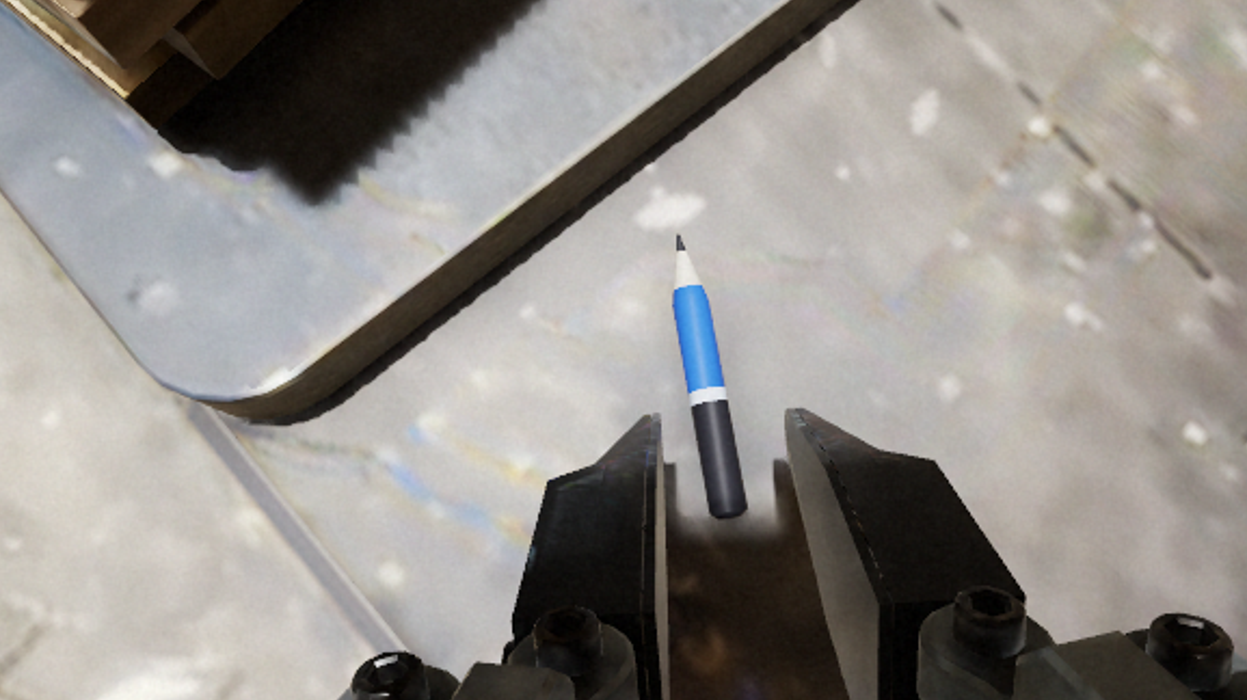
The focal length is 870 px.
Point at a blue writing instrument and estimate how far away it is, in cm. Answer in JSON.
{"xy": [690, 310], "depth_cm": 17.2}
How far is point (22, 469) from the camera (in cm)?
16.6
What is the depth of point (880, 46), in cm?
20.0
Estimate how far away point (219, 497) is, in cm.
16.8
